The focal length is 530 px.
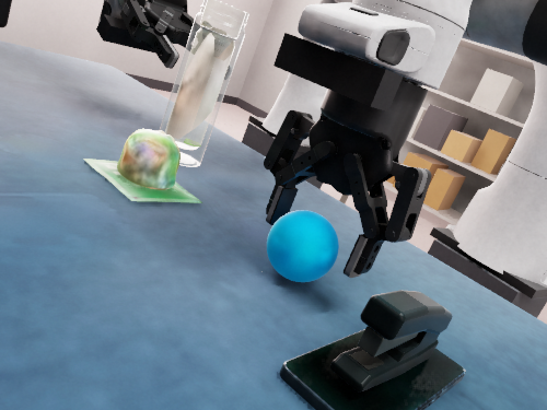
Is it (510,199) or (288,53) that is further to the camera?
(510,199)

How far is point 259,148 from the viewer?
109.7cm

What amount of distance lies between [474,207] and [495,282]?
0.409ft

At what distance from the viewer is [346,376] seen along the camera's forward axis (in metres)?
0.32

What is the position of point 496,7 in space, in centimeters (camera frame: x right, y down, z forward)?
(17.2, -15.3, 40.9)

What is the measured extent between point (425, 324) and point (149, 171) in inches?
11.98

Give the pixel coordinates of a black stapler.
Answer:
[393,349]

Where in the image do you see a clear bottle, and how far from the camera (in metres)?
(223, 21), 0.606 metres

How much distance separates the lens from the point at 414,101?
39.8cm

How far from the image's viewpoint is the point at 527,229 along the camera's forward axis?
2.368 feet

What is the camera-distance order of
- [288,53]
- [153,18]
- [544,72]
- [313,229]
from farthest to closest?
1. [544,72]
2. [153,18]
3. [313,229]
4. [288,53]

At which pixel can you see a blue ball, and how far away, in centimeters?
(306, 256), 43.5 centimeters

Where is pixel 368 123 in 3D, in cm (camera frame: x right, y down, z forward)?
(7.1, -6.2, 39.5)

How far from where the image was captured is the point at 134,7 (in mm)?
629

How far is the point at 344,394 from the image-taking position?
1.063ft

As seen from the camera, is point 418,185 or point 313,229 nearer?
point 418,185

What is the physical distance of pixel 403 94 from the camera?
0.39 metres

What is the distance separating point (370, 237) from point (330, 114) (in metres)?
0.10

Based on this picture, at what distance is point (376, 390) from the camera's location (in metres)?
0.34

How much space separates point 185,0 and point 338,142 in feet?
1.28
